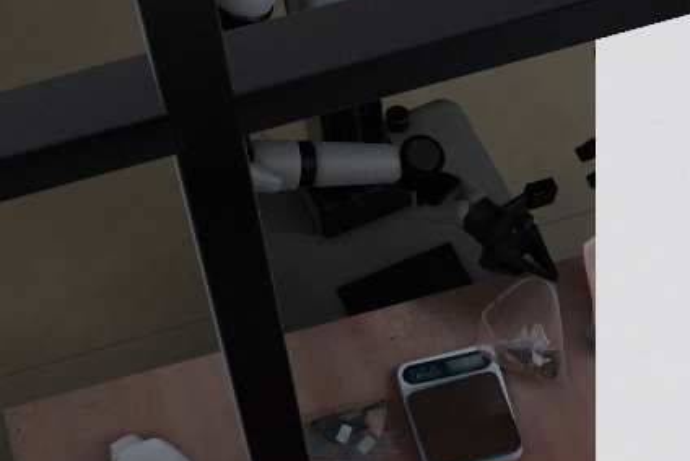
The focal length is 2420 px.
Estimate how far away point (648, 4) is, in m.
1.709
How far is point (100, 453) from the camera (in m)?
3.241
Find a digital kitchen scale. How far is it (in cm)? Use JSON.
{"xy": [443, 393], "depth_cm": 322.7}
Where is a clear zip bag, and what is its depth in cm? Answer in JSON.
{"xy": [513, 341], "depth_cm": 320.4}
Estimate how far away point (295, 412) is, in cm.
201.7
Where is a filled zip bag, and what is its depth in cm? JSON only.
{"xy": [352, 424], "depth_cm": 319.5}
